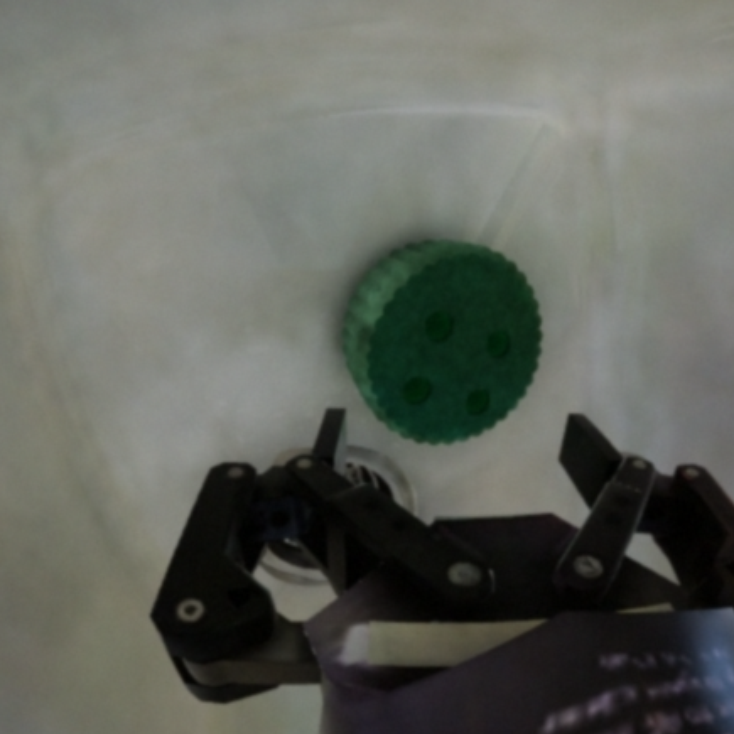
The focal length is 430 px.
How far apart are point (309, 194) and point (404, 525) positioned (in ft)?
0.522

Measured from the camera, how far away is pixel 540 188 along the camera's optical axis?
0.218 meters

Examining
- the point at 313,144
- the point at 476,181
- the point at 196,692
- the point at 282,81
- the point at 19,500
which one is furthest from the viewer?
the point at 476,181

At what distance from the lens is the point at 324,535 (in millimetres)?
118

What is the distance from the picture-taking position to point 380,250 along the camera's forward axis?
209 millimetres

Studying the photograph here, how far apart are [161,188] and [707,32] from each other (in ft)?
0.834

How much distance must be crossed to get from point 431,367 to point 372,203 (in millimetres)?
84

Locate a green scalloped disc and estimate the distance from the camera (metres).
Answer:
(429,368), 0.193 metres

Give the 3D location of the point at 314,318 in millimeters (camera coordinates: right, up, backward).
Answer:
(-26, 24, -213)

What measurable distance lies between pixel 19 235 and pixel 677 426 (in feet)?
1.235

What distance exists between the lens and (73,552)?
6.12 inches

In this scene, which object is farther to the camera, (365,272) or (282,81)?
(365,272)

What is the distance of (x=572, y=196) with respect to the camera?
223 mm

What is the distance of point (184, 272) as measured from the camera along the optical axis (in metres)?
0.186

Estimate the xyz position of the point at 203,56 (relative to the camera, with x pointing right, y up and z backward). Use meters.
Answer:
(-0.067, 0.126, -0.134)

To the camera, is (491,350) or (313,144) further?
(491,350)

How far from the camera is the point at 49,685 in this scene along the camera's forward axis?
0.099m

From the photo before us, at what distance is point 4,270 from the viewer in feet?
0.469
